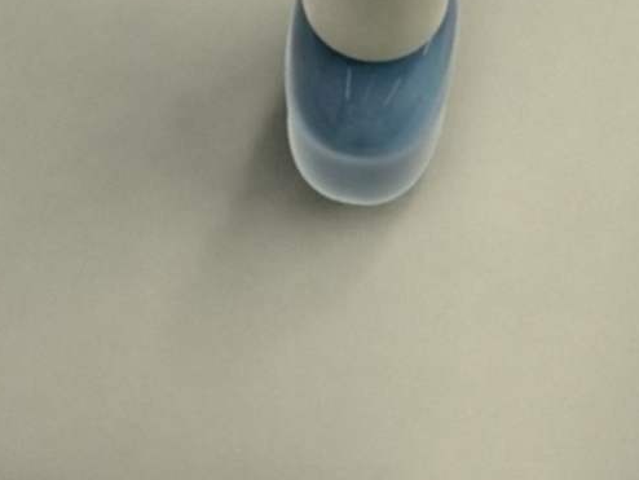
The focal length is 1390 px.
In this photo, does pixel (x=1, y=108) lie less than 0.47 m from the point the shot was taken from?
yes
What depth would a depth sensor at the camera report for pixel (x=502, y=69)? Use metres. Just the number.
0.205
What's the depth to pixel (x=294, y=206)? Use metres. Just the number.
0.200
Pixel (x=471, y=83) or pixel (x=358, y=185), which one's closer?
pixel (x=358, y=185)
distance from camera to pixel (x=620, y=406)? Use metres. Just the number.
0.193
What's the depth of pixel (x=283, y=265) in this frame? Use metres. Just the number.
0.198
